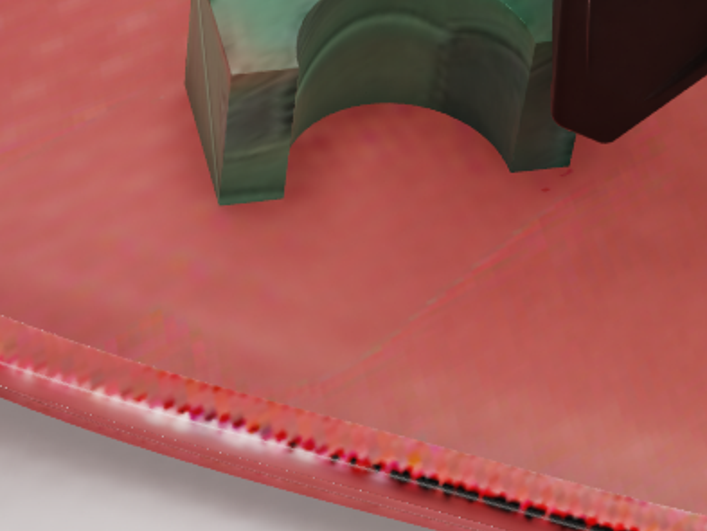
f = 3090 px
What's the camera depth reading for the green block located at (486, 18)? (Unit: inches) Round it. Write numbers in words. -> Nineteen inches.
What's the depth of the surface at (421, 479) in this frame? (Unit: inches) Round it. Write numbers in words. -> Seventeen inches.
how far away is the surface at (20, 321) from the camera in this shot
(Unit: inches) Round it. Write numbers in words. -> Nineteen inches.
What distance is the surface at (139, 438) from the camera at? (Unit: inches) Round it. Write numbers in words. -> Eighteen inches.
